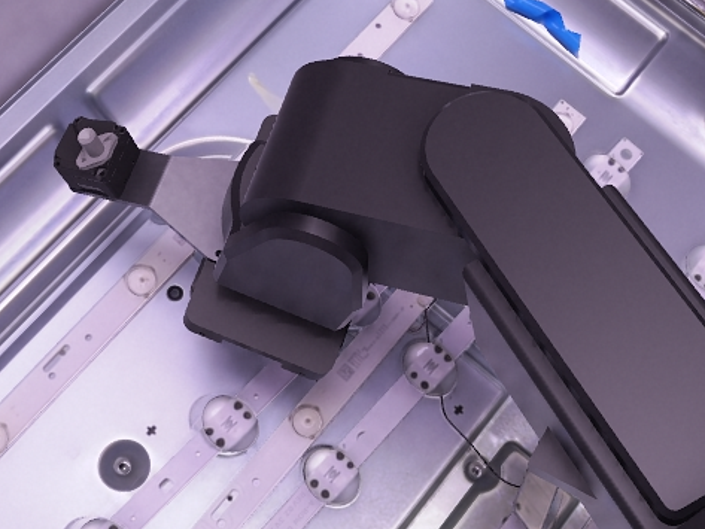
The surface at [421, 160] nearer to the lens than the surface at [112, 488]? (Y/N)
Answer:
Y
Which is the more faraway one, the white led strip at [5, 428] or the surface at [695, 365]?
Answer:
The white led strip at [5, 428]
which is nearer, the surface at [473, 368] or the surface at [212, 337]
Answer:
The surface at [212, 337]
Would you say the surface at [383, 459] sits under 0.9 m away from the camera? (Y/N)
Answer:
Y
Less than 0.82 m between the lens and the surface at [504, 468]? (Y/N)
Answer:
Y
